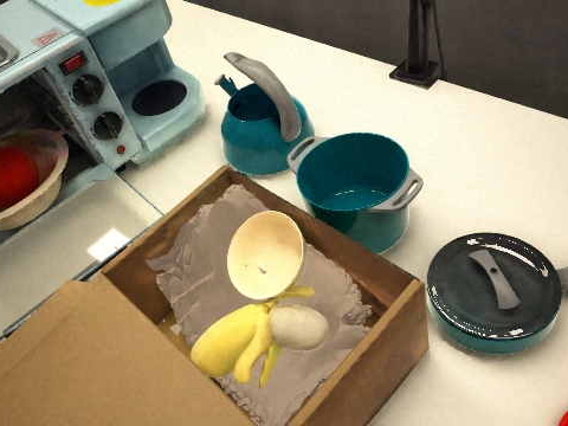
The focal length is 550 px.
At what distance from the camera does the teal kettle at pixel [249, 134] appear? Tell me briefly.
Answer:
About 655 mm from the camera.
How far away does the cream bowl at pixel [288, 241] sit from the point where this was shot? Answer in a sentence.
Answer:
It's about 525 mm away.
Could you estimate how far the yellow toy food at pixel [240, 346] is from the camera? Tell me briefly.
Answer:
Approximately 466 mm.
